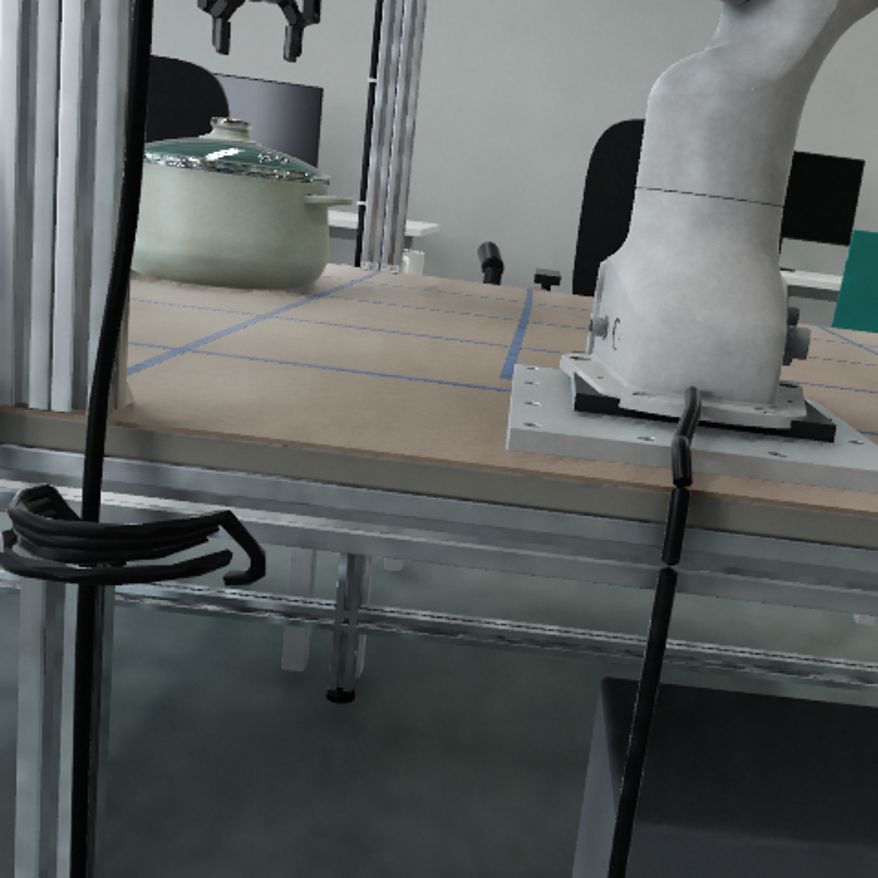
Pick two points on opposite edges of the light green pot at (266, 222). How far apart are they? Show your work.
Actual size ≈ 13.2 cm
Opposite edges: (234, 288), (249, 172)
Size in the image = √((249 − 234)² + (288 − 172)²) = 117 px
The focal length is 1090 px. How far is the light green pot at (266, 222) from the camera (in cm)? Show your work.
Distance from the camera = focal length × actual size / size in the image = 1090 × 13.2 / 117 = 123.0 cm
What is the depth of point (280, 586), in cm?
236.7
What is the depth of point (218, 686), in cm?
188.2
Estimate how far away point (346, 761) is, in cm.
169.5
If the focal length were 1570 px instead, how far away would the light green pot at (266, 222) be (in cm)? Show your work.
Distance from the camera = focal length × actual size / size in the image = 1570 × 13.2 / 117 = 177.1 cm
